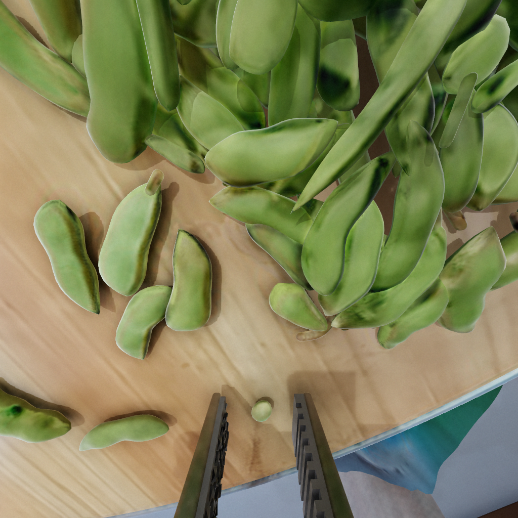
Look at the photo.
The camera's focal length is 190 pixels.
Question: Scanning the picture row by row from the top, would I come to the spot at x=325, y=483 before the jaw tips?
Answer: no

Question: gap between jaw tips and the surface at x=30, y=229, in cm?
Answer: 11.9 cm

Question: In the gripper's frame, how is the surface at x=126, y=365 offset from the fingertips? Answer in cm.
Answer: left: 6.2 cm, up: 1.9 cm and forward: 0.8 cm

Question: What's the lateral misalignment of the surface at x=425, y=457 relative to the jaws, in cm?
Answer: right: 12.4 cm

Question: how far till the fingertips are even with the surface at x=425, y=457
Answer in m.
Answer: 0.035 m

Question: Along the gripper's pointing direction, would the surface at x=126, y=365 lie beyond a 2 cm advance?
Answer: no

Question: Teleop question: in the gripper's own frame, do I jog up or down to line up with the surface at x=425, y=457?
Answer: down

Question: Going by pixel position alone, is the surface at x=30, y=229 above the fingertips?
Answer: yes

